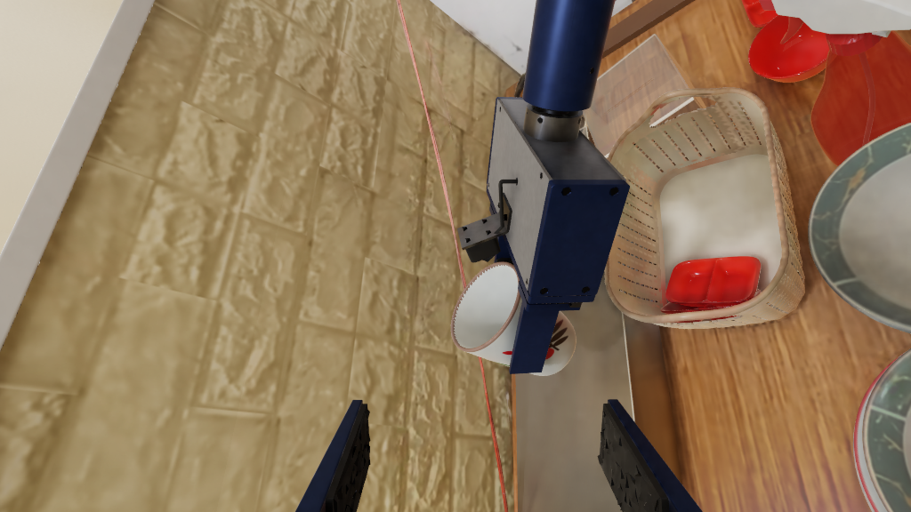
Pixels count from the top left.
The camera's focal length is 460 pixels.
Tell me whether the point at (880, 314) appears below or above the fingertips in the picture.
Above.
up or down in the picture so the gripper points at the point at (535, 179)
Up.
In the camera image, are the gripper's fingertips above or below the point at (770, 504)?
Above.
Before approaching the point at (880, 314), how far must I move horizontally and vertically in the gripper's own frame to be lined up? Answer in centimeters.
30.4 cm right, then 1.2 cm down.
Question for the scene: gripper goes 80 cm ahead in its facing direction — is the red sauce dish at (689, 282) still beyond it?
No.
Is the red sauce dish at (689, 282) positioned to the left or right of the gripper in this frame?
Right.
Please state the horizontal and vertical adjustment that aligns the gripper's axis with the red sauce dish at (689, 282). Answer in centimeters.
24.7 cm right, then 3.4 cm down.
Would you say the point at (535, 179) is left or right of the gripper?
Right.
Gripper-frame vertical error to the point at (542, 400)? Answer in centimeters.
15.9 cm down.
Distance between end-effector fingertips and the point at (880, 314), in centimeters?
34.8 cm.
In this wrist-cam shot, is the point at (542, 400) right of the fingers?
Yes.
